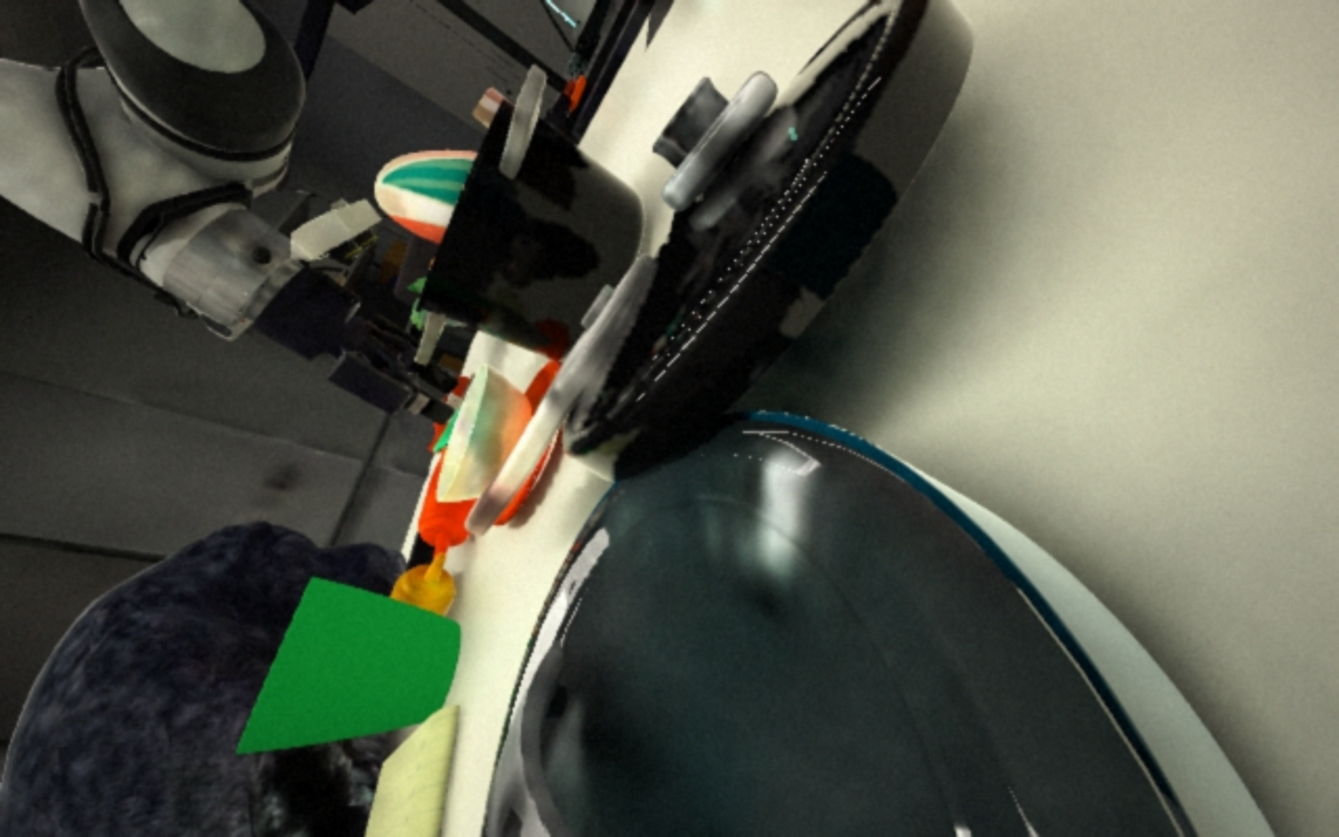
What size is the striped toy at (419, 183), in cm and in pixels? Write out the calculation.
True size ~ 3.4 cm
Edge pixels: (402, 225), (433, 150)
Size in pixels = sqrt((433 - 402)**2 + (225 - 150)**2) = 81 px
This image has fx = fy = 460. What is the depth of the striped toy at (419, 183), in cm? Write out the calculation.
Depth = focal length * true size / size in pixels = 460 * 3.4 / 81 = 19.3 cm
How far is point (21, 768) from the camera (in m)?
0.22
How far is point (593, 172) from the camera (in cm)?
22.0
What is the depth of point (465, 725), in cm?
20.9
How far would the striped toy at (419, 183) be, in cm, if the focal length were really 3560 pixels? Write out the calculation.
Depth = focal length * true size / size in pixels = 3560 * 3.4 / 81 = 149.4 cm
